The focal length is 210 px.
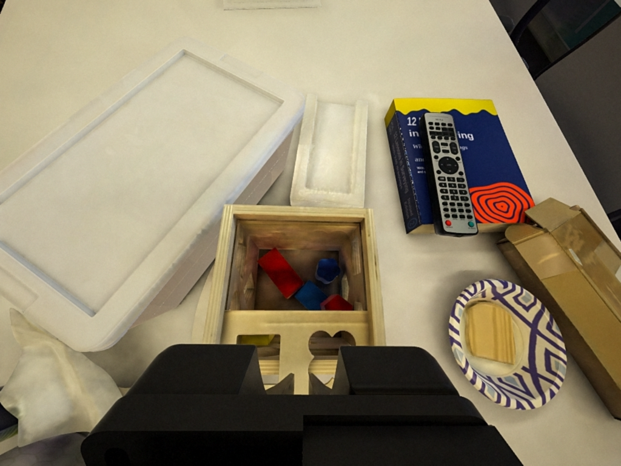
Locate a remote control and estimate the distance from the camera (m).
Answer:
[446,169], 0.303 m

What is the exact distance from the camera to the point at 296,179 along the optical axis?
0.33m

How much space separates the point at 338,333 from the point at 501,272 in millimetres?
277

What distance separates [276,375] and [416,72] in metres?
0.63

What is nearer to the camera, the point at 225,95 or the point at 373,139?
the point at 225,95

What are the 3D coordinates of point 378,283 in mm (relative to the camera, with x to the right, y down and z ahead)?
(57, 42, 177)

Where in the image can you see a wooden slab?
(490, 332)

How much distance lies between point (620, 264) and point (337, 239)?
0.40 m

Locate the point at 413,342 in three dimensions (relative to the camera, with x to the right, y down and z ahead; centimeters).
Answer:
(14.4, 15.3, 29.5)

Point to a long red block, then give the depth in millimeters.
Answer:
[281, 270], 275 millimeters

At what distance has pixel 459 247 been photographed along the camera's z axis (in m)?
0.34

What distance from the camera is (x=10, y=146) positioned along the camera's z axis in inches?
13.98

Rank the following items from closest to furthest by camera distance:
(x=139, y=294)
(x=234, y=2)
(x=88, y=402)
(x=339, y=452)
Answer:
1. (x=339, y=452)
2. (x=139, y=294)
3. (x=88, y=402)
4. (x=234, y=2)

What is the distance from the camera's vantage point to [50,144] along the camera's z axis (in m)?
0.22

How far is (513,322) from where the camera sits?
30.6 cm

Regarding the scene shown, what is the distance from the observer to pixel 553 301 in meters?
0.29

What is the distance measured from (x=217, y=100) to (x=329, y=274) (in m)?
0.26

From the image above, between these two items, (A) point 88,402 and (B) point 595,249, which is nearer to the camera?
(A) point 88,402

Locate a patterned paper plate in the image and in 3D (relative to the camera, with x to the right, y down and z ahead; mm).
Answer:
(533,345), at (305, 153, 288)

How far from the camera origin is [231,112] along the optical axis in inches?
10.00

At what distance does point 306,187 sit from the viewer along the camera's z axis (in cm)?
34.7
